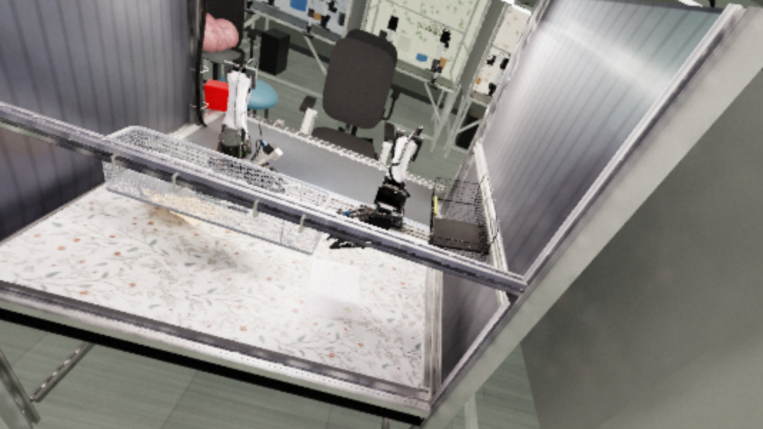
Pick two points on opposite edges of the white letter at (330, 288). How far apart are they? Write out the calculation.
Physical size: about 15.8 cm
Endpoints: (308, 284), (358, 294)
Size in the image = sqrt((358 - 308)^2 + (294 - 284)^2) = 51 px
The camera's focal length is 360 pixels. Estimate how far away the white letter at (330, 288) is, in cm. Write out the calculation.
Depth = focal length * physical size / size in the image = 360 * 15.8 / 51 = 111.5 cm
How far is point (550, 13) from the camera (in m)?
1.166
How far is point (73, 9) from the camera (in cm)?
90.0
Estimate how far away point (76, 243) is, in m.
0.947
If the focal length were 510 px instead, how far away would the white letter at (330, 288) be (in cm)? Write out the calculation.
Depth = focal length * physical size / size in the image = 510 * 15.8 / 51 = 158.0 cm
